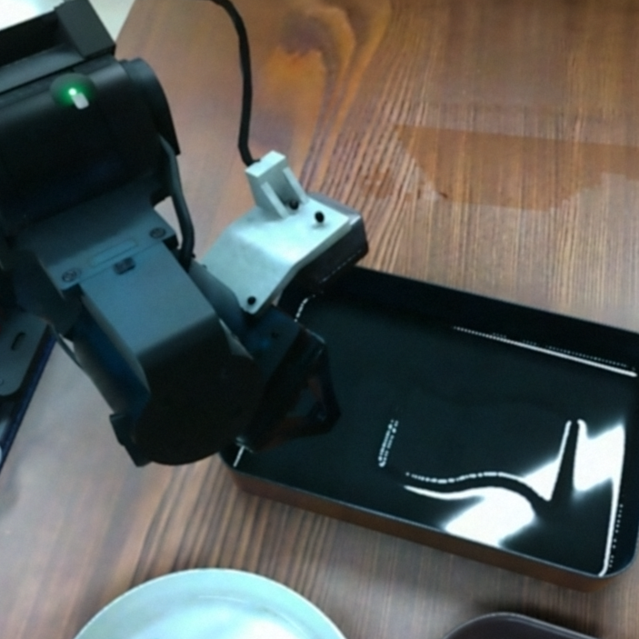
Give me the range from the camera to the point at (444, 206). I need it in cm. A rough figure will do.

~84 cm

Where along the depth axis is the point at (381, 141), counting from the camera? I need it in cm. A rough figure will do.

~88 cm

The point at (41, 234) closer than the point at (367, 300)? Reply YES or NO.

YES

